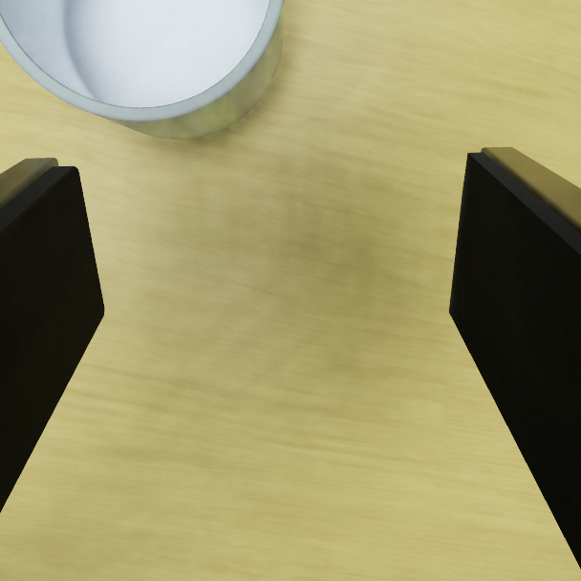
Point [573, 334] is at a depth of 5cm.
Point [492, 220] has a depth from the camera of 6cm.
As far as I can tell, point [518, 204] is 5cm from the camera.
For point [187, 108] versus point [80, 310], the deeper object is point [187, 108].
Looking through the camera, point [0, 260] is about 5cm away.
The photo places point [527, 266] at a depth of 5cm.
